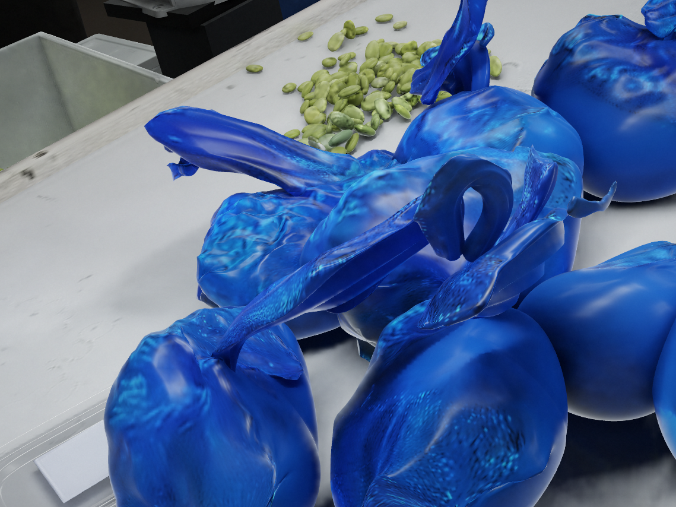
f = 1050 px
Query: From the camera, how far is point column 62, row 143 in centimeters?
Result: About 114.3 centimeters
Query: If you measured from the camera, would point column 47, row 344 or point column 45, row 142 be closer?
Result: Point column 47, row 344
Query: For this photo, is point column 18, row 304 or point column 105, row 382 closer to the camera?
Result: Point column 105, row 382
